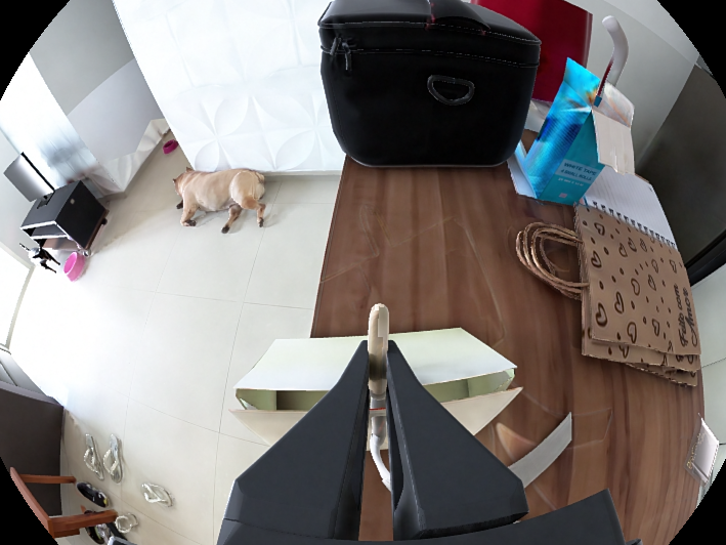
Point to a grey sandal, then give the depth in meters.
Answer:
[117,468], 0.749 meters

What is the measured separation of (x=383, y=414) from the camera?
10.3 cm

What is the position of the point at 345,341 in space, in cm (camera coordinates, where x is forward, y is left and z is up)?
(17.1, 1.1, -4.3)

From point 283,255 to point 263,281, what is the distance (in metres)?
0.155

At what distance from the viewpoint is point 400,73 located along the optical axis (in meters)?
0.177

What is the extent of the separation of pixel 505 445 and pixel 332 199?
4.629 ft

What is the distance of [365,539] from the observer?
0.121 m

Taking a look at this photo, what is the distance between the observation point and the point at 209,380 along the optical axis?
101.0 cm

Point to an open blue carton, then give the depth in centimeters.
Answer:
(570, 159), 19.2 centimeters

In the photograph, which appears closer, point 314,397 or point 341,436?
point 341,436

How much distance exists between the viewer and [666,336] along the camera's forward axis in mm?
146

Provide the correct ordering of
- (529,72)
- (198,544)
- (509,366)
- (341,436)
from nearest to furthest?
(341,436)
(509,366)
(529,72)
(198,544)

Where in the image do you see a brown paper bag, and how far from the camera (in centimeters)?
(653, 359), 14.3 centimeters

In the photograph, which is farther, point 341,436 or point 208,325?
point 208,325

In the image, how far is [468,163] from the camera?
0.254 m

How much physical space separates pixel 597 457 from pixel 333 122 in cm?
37.0

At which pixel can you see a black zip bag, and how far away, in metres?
[440, 101], 0.198 metres

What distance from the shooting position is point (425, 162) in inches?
9.98

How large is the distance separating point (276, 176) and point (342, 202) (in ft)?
4.892

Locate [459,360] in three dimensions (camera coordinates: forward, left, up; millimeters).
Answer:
(126, -47, -43)

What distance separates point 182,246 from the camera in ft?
4.449
